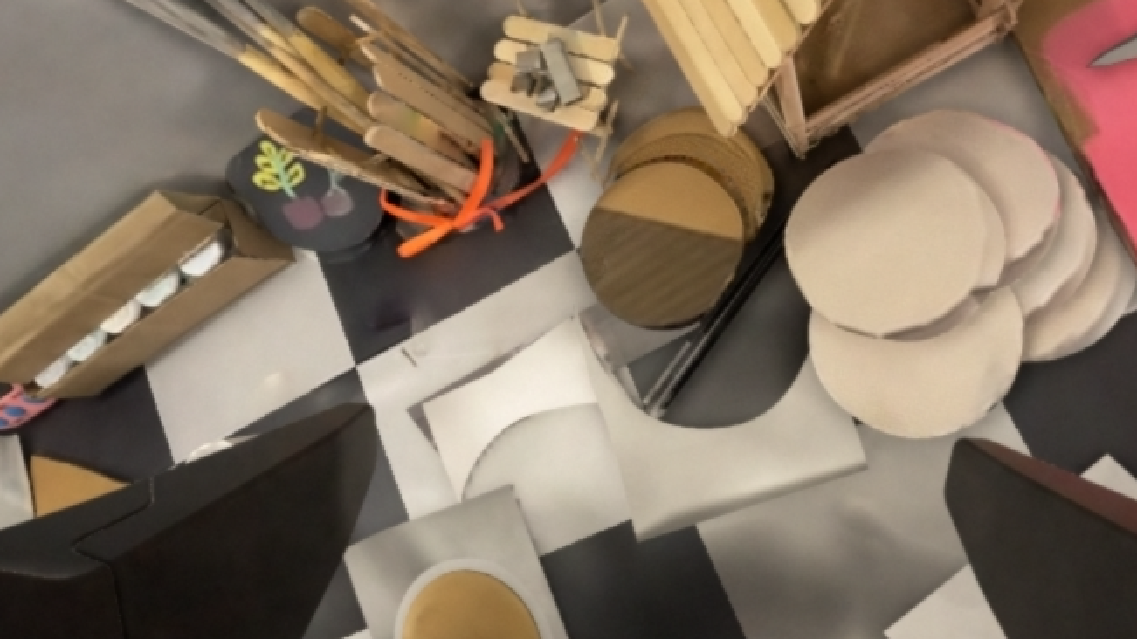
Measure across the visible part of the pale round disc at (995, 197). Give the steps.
Physical size: about 7.2 cm
Edge pixels: (918, 115), (1046, 252)
Size in the image = sqrt((1046 - 918)^2 + (252 - 115)^2) = 187 px
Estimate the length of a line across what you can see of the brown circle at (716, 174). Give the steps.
Physical size: about 7.3 cm
Edge pixels: (627, 138), (771, 197)
Size in the image = sqrt((771 - 627)^2 + (197 - 138)^2) = 156 px
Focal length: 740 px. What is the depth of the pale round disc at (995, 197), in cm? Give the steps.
Distance = focal length * physical size / size in the image = 740 * 7.2 / 187 = 28.5 cm
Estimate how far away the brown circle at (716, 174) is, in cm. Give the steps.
Distance = focal length * physical size / size in the image = 740 * 7.3 / 156 = 34.6 cm
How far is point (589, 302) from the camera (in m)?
0.362
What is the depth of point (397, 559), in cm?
38.8
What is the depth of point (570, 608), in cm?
35.7
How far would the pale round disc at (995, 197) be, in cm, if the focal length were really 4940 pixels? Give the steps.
Distance = focal length * physical size / size in the image = 4940 * 7.2 / 187 = 190.2 cm
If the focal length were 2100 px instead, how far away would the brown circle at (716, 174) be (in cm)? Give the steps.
Distance = focal length * physical size / size in the image = 2100 * 7.3 / 156 = 98.3 cm
